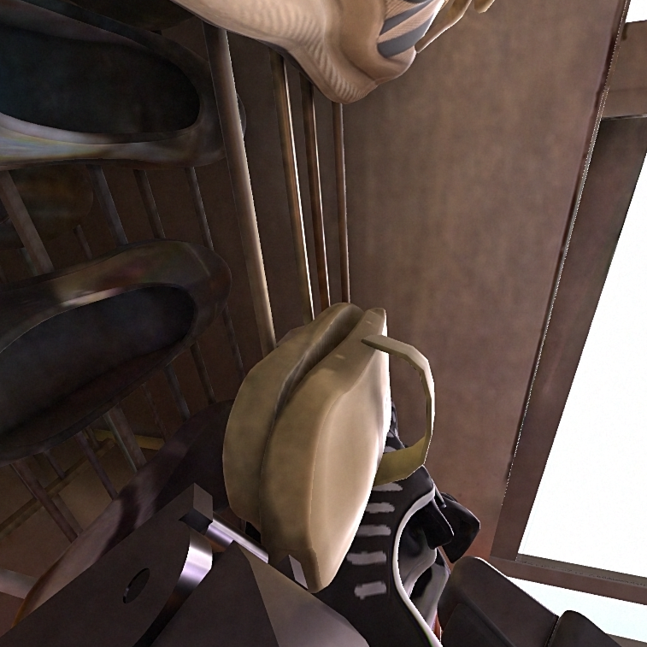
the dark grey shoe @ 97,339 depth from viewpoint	23.5 cm
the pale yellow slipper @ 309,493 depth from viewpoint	9.3 cm
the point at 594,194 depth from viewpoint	29.4 cm
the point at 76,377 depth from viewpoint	22.2 cm
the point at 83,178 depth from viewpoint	36.9 cm
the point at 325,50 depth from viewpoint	15.8 cm
